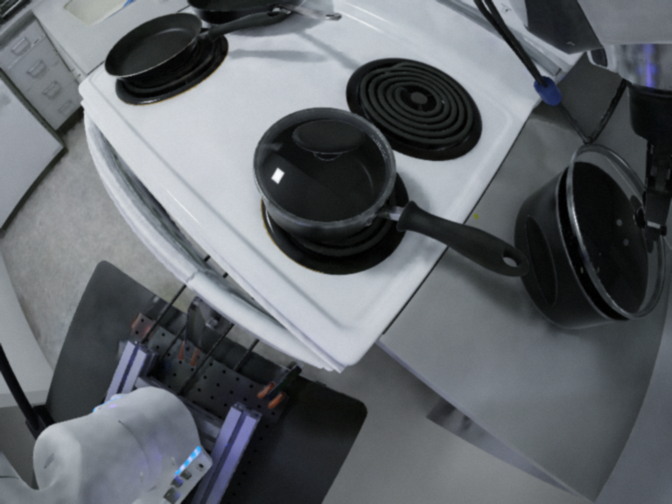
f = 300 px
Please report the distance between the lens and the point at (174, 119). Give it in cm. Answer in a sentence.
The camera is separated from the point at (174, 119) by 39.9 cm.
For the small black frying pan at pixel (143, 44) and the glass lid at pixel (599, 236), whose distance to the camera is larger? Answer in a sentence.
Comparing the glass lid at pixel (599, 236) and the small black frying pan at pixel (143, 44), the more distant object is the small black frying pan.
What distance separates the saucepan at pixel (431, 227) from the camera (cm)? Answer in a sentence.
The saucepan at pixel (431, 227) has a depth from the camera of 28.1 cm.
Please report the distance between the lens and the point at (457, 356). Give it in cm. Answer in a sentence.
From the lens, the point at (457, 356) is about 33.2 cm away.
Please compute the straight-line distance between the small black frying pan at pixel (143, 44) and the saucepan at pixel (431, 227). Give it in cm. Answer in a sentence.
The segment joining the small black frying pan at pixel (143, 44) and the saucepan at pixel (431, 227) has a length of 65.6 cm.
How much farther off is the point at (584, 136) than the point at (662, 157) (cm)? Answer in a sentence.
Relative to the point at (662, 157), the point at (584, 136) is further back by 6.7 cm.
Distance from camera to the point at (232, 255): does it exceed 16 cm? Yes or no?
Yes
